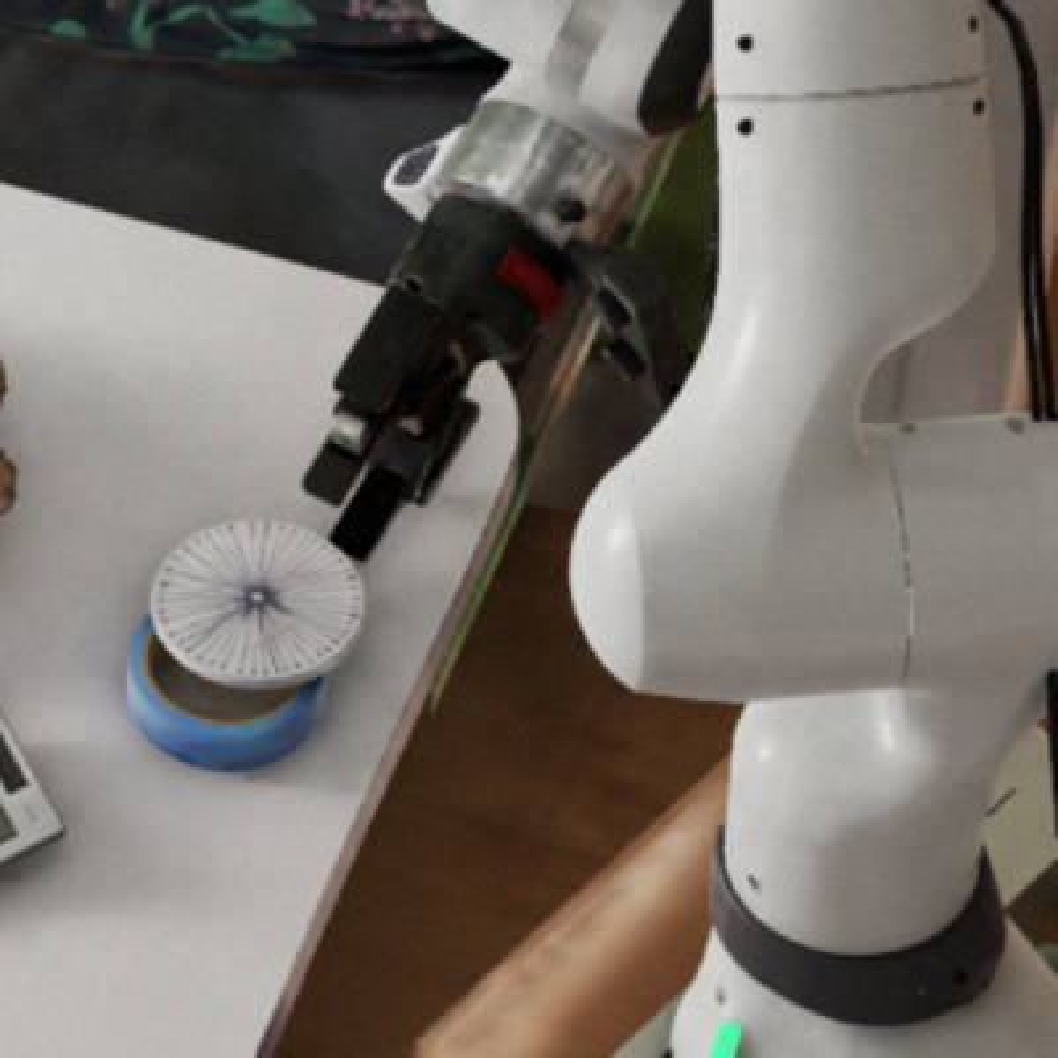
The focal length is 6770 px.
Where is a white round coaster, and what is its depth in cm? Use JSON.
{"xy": [226, 625], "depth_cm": 322.8}
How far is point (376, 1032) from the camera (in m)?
4.036
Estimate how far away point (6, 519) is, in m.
3.316
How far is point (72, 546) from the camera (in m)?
3.306
